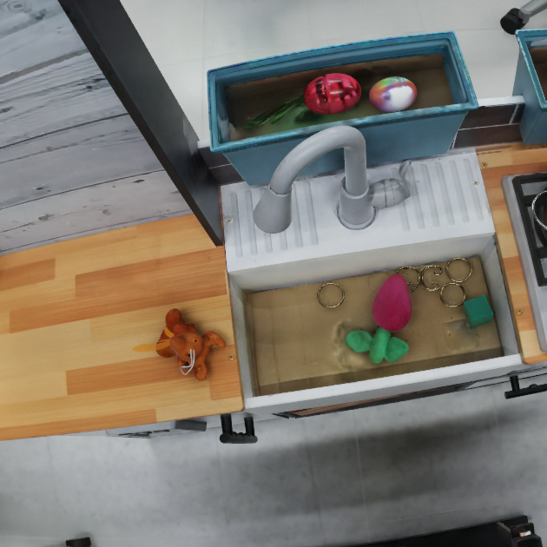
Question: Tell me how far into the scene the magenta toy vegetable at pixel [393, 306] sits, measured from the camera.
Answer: 0.691 meters

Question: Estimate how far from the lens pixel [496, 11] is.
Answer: 1.410 meters

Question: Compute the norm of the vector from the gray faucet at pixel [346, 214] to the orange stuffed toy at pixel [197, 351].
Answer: 0.228 meters

